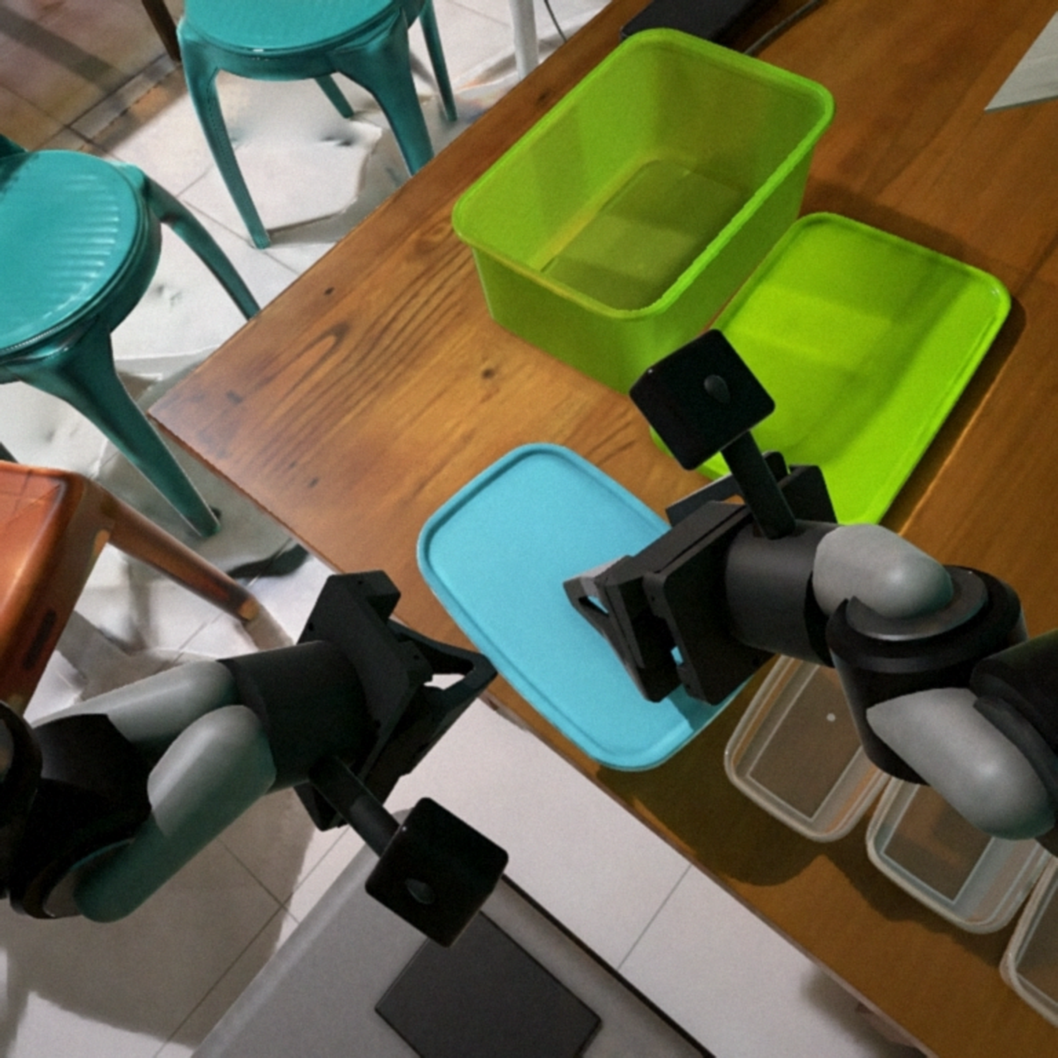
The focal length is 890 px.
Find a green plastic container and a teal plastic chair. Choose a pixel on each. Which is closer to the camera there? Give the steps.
Green plastic container: at (580, 199), depth ≈ 67.3 cm
Teal plastic chair: at (386, 73), depth ≈ 138.7 cm
Depths: 67.3 < 138.7
Closer to the camera: green plastic container
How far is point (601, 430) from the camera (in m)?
0.594
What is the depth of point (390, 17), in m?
1.378
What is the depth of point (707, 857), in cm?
46.6
